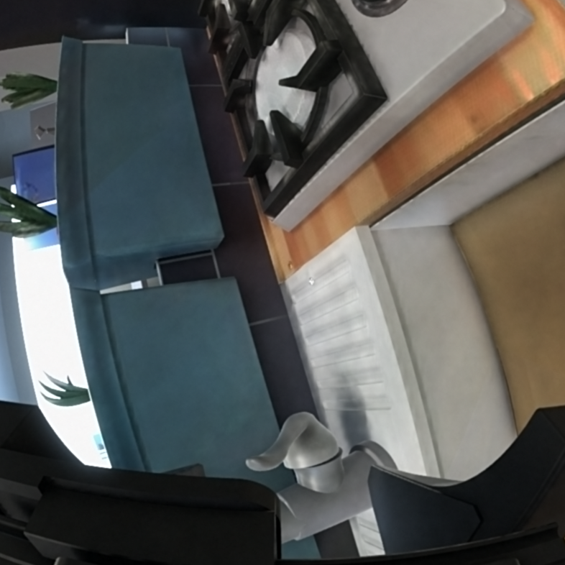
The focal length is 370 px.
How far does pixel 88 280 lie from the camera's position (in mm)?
260

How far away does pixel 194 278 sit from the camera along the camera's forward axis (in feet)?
0.967

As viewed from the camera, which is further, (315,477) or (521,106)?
(315,477)

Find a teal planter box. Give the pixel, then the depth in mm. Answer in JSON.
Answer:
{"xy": [139, 108], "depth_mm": 281}

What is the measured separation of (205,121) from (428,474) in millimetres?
356

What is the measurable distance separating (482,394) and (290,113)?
0.228 metres

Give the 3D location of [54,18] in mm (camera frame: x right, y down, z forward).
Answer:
(-251, -302, 292)

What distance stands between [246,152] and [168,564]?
28.2 centimetres

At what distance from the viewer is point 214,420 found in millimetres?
232

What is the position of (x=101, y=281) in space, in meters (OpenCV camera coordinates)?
(-0.147, -0.004, 0.282)

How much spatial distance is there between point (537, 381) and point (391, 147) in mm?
185

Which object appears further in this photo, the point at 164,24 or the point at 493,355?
the point at 164,24

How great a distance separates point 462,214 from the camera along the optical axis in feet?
0.797

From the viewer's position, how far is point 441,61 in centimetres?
12.6

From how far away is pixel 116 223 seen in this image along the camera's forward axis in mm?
244

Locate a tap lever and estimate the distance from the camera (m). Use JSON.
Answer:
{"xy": [304, 432], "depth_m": 0.207}

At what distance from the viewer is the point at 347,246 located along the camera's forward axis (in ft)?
0.751

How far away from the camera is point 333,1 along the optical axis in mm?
167

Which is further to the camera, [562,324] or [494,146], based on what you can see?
[562,324]
